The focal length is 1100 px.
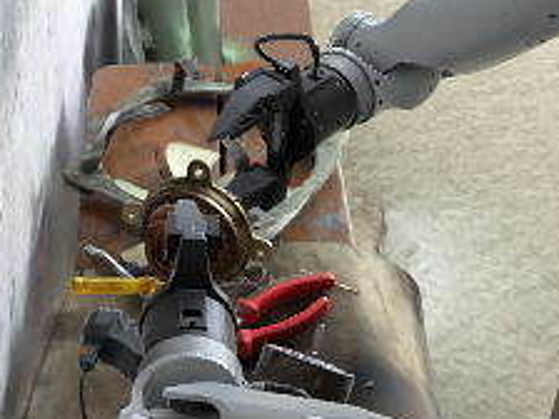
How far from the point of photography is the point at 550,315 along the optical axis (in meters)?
1.908

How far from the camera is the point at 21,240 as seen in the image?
122.9 cm

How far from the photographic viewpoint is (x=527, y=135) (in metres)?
2.274

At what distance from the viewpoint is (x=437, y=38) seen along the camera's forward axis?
3.528 feet

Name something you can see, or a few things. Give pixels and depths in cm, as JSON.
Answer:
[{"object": "red handled pliers", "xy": [283, 332], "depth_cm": 117.8}]

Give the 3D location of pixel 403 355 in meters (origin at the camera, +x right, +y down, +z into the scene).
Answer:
(0.130, 0.156, 1.249)

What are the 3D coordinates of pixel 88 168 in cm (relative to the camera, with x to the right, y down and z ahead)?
(-23.6, -5.0, 135.4)

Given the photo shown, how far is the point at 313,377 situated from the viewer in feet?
3.489

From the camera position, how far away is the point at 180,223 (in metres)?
0.848

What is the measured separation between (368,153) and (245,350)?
1.100 m

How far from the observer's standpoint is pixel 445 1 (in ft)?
3.520

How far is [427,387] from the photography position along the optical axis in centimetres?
128.0
